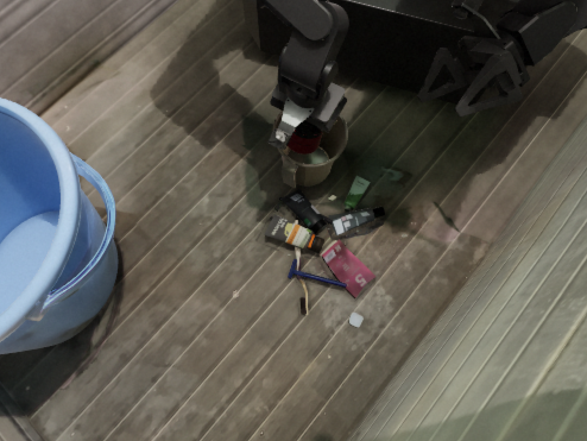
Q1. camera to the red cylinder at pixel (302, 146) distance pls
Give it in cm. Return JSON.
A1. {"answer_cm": 81.0}

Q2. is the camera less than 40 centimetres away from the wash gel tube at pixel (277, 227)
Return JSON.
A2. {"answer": false}

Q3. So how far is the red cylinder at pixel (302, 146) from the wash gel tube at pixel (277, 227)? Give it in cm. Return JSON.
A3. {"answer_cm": 17.8}

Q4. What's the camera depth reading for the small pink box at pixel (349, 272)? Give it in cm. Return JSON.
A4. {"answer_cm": 88.8}

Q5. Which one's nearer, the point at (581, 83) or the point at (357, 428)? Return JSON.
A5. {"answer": "point at (357, 428)"}

